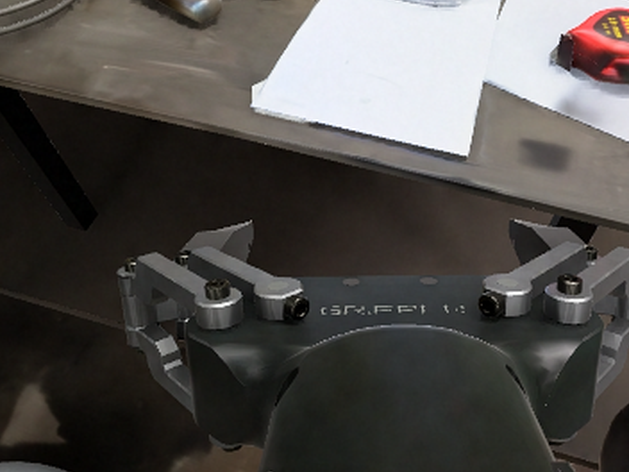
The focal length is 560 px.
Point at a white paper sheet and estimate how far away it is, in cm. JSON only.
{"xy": [390, 90], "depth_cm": 50.0}
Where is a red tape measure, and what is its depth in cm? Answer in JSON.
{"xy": [626, 58], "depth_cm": 48.1}
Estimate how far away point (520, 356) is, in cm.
11.1
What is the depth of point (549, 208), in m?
0.43
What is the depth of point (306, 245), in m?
1.20
